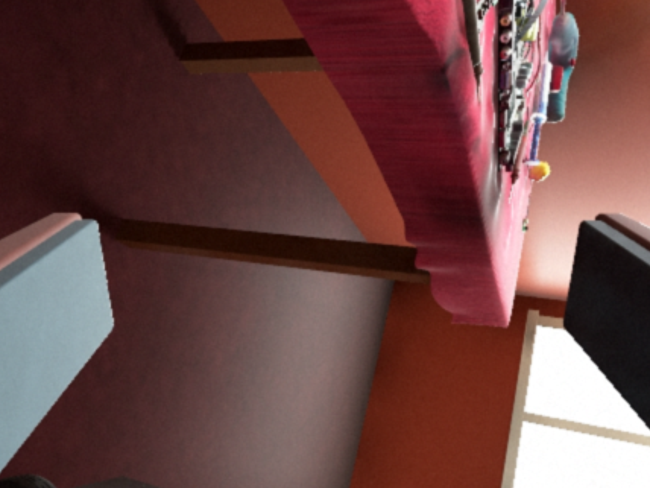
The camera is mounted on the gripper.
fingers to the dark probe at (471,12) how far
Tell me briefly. About 12.4 inches straight-line.
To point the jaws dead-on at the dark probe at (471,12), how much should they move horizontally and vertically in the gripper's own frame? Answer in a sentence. The gripper should go 3.4 inches right and 2.2 inches up.
